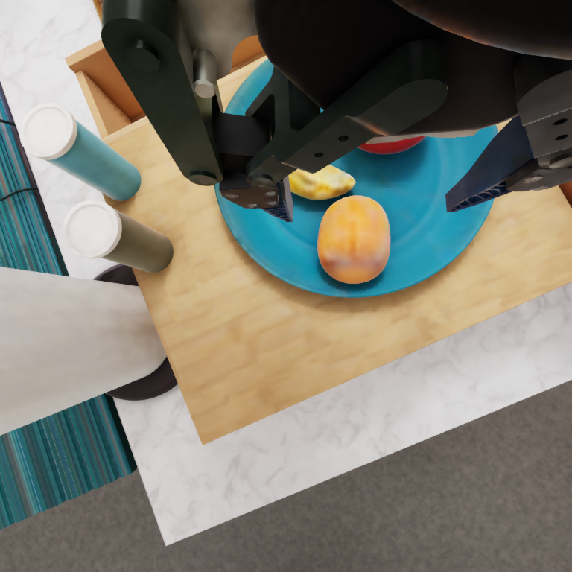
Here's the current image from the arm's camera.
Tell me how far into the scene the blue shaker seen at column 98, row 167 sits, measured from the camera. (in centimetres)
24.4 centimetres.

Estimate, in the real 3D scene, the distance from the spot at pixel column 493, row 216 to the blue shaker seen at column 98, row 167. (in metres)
0.352 metres.

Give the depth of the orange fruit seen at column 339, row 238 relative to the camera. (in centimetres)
22.4 centimetres.

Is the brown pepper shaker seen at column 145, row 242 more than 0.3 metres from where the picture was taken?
No.

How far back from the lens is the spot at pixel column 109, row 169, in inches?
10.0 inches.

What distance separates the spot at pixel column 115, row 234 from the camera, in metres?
0.201 metres.

